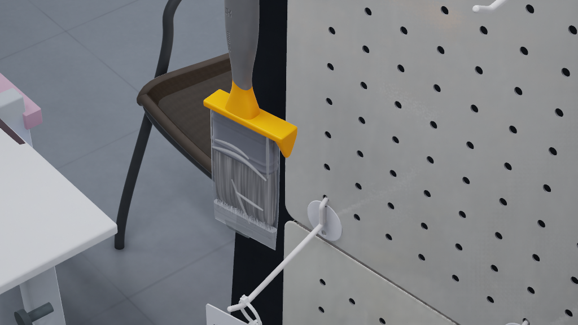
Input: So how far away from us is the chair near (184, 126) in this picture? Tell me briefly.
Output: Around 2849 millimetres.
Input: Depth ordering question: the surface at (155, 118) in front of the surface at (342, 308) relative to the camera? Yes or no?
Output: no
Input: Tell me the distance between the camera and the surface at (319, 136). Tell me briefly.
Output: Maybe 1054 millimetres.
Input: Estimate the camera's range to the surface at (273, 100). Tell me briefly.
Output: About 1213 millimetres.
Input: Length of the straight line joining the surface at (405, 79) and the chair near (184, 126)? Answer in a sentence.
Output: I get 1907 millimetres.
